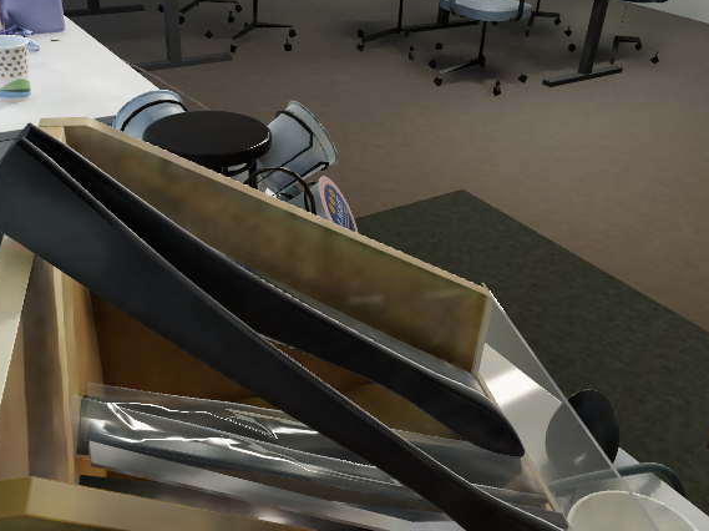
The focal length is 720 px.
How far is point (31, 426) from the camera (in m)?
0.153
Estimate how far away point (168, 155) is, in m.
0.257
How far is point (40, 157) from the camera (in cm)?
16.0
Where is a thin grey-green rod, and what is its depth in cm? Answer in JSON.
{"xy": [657, 468], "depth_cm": 65.8}
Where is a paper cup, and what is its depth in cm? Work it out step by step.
Position in the image: (14, 60)
Edges: (2, 35), (5, 101)
Size in the image = √((5 - 2)² + (101 - 35)²) = 66 px
True size ≈ 12.7 cm
Distance from the camera = focal length · true size / size in the image = 720 · 12.7 / 66 = 138.5 cm
